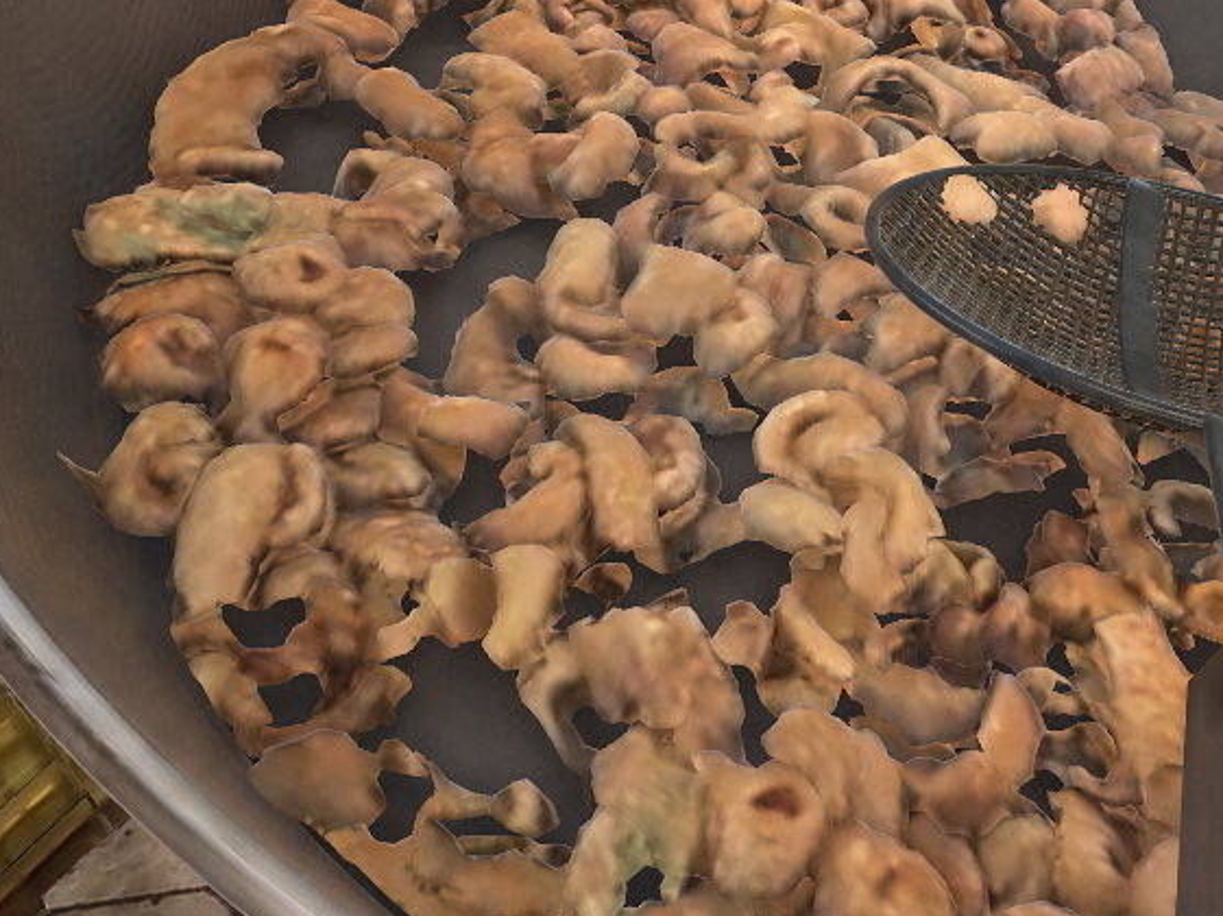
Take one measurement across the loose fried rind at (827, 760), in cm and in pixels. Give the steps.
Physical size ≈ 2.3 cm
Endpoints: (784, 712), (852, 787)
Apparent size = √((852 − 784)² + (787 − 712)²) = 101 px
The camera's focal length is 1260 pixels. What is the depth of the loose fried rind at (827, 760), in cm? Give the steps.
Depth = focal length × physical size / apparent size = 1260 × 2.3 / 101 = 28.7 cm
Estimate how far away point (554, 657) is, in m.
0.318
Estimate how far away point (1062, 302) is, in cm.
41.4
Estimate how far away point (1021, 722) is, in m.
0.314
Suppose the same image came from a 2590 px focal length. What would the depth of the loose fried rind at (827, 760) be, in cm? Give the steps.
Depth = focal length × physical size / apparent size = 2590 × 2.3 / 101 = 59.0 cm
